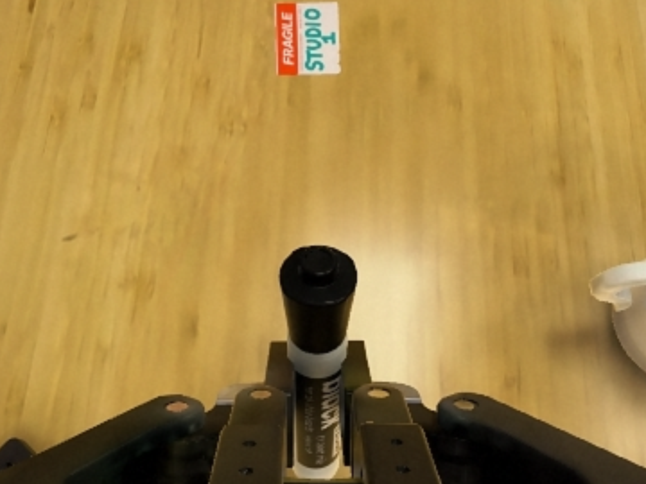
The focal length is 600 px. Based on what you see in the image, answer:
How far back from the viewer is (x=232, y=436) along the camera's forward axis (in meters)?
0.11

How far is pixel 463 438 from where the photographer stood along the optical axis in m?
0.13

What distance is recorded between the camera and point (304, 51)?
0.36 m

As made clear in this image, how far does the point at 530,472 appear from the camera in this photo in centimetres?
11.3

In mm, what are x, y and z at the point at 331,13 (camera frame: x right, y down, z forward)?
(4, -135, 370)

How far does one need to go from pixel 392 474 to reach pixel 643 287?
22.5 centimetres

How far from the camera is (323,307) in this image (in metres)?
0.14

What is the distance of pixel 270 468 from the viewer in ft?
0.32

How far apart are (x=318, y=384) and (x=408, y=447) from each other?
62mm

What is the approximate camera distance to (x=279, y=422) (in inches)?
4.82

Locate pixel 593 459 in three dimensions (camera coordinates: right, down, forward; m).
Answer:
(0.049, 0.040, 0.109)

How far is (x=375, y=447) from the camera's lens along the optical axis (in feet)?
0.34

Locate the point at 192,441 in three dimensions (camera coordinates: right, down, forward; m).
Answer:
(-0.028, 0.043, 0.126)

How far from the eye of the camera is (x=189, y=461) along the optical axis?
5.00 inches

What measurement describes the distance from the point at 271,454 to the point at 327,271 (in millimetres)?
46
